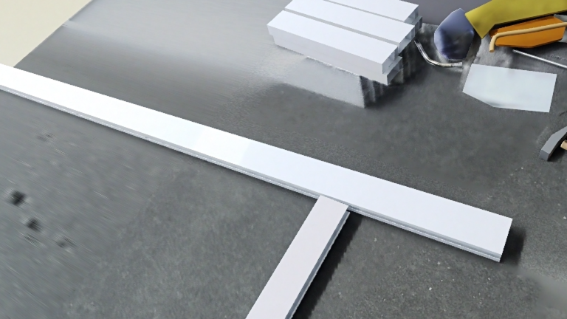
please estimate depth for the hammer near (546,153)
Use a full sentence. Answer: In camera coordinates, the hammer near (546,153) has a depth of 1.02 m.
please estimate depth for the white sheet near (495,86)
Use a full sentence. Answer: In camera coordinates, the white sheet near (495,86) has a depth of 1.19 m.
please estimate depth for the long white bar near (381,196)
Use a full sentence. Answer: In camera coordinates, the long white bar near (381,196) has a depth of 1.02 m.
